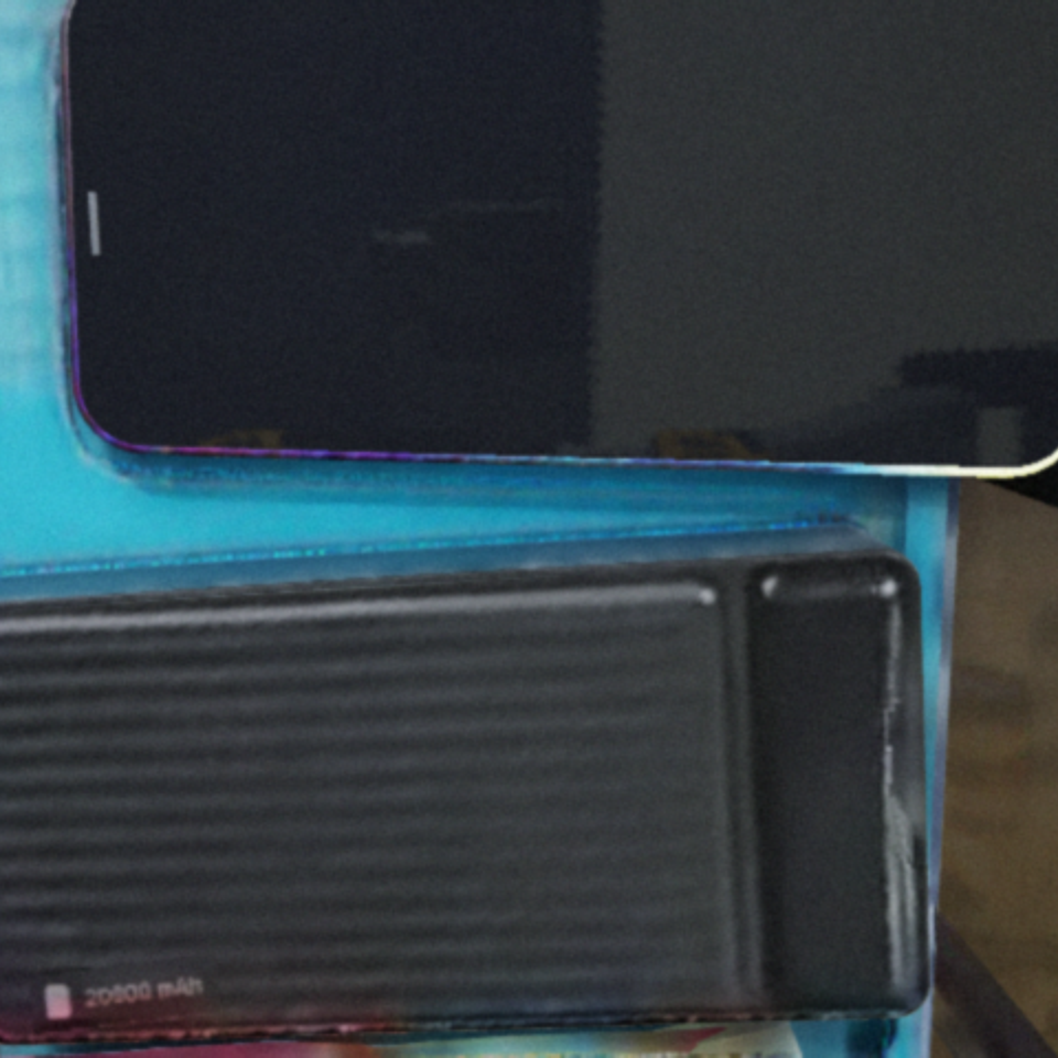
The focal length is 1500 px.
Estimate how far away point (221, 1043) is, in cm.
23.7
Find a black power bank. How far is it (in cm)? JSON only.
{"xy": [463, 719], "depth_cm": 19.9}
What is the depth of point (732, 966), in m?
0.202
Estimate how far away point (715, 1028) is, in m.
0.224
